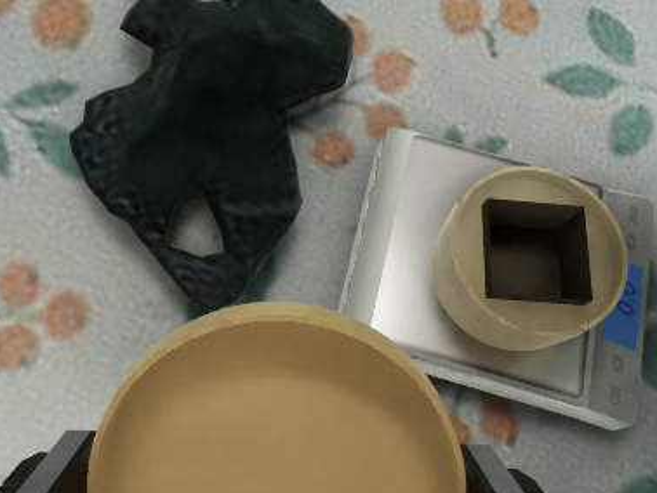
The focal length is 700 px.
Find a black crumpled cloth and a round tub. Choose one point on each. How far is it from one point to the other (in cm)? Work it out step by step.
Black crumpled cloth: pixel (233, 113), depth ≈ 30.6 cm
Round tub: pixel (534, 283), depth ≈ 28.0 cm
Offset in the image plane ≈ 14.2 cm
Depth offset = 30.6 - 28.0 = 2.6 cm
Straight-line distance = sqrt(offset in the image plane^2 + depth offset^2) = sqrt(14.2^2 + 2.6^2) = 14.4 cm
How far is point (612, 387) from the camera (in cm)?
28.1
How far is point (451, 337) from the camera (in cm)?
27.7
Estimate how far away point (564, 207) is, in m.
0.268
